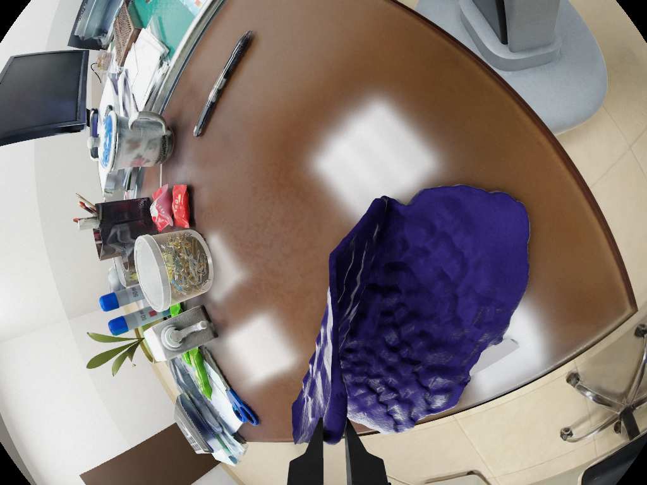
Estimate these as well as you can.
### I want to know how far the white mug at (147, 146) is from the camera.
approximately 28.3 cm

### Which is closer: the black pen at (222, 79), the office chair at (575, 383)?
the black pen

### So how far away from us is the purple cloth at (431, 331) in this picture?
approximately 17.7 cm

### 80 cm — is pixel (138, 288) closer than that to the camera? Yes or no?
yes

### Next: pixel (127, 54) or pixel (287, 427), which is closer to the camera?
pixel (287, 427)

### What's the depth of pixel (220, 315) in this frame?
approximately 33.0 cm

